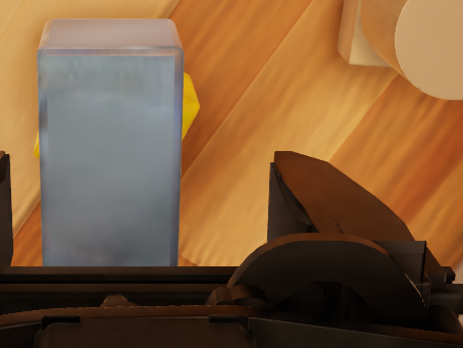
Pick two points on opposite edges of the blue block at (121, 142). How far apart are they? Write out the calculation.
Actual size ≈ 2.9 cm
Endpoints: (38, 142), (181, 142)
Size in the image = 181 - 38 = 143 px
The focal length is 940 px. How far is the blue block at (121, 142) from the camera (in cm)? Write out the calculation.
Depth = focal length · actual size / size in the image = 940 · 2.9 / 143 = 19.1 cm
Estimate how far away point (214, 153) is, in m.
0.256
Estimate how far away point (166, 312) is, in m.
0.125
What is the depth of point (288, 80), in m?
0.249
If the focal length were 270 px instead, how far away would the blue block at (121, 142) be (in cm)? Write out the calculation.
Depth = focal length · actual size / size in the image = 270 · 2.9 / 143 = 5.5 cm
